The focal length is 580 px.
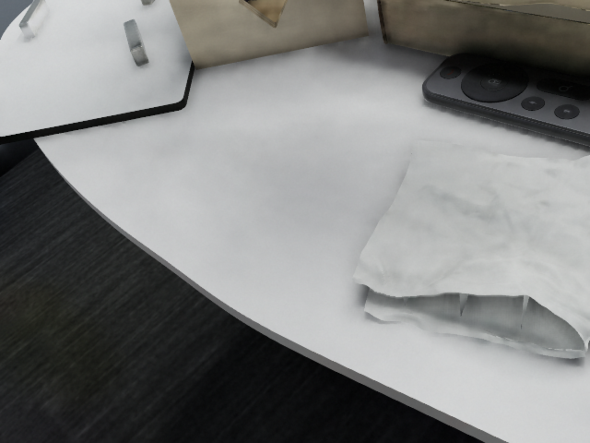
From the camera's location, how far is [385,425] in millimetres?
1035

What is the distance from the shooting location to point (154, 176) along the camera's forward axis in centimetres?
38.5

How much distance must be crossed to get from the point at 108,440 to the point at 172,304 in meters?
0.32

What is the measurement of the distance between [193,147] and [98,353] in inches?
40.35

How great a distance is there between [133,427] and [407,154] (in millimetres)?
993

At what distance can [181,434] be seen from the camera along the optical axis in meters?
1.11

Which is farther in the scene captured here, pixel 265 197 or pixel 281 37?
pixel 281 37

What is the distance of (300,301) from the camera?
0.944 feet

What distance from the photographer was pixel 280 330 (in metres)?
0.28

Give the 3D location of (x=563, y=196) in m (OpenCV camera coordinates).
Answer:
(0.131, -0.012, 0.284)

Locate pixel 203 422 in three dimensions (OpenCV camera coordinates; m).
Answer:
(-0.176, 0.384, 1.120)

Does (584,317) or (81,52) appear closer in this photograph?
(584,317)

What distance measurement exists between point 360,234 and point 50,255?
143.1 cm

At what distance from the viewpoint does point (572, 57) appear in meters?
0.34

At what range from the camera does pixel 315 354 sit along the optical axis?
26.8 cm

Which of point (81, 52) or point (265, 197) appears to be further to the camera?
point (81, 52)

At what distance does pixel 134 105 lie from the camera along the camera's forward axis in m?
0.44
